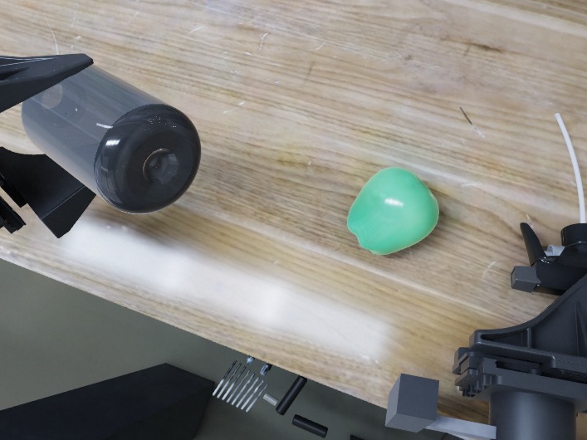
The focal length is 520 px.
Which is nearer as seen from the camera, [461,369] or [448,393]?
[461,369]

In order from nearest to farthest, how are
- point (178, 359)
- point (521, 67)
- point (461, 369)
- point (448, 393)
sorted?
point (461, 369) → point (448, 393) → point (521, 67) → point (178, 359)

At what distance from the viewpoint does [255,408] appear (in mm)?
1323

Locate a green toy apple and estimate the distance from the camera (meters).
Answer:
(397, 224), 0.417 meters

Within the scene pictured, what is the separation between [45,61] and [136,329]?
118.4 cm

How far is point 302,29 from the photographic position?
20.70 inches

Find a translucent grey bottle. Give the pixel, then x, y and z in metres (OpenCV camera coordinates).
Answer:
(157, 153), at (-0.072, -0.036, 0.280)

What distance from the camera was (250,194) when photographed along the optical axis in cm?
50.5

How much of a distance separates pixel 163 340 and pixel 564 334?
116.6 centimetres

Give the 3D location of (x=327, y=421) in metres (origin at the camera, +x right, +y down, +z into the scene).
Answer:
(0.085, 0.493, 1.294)

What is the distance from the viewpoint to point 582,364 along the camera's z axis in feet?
1.120

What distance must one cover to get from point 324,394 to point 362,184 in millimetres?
938

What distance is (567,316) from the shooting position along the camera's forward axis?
374 millimetres

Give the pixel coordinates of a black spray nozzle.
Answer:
(585,240)

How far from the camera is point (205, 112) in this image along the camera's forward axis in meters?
0.525

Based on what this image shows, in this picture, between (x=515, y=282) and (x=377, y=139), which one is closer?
(x=515, y=282)

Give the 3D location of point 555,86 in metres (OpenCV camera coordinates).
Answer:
(0.250, -0.127, 0.482)

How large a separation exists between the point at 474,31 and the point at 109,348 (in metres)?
1.228

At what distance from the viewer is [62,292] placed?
56.66 inches

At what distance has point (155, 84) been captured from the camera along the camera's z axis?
1.763 ft
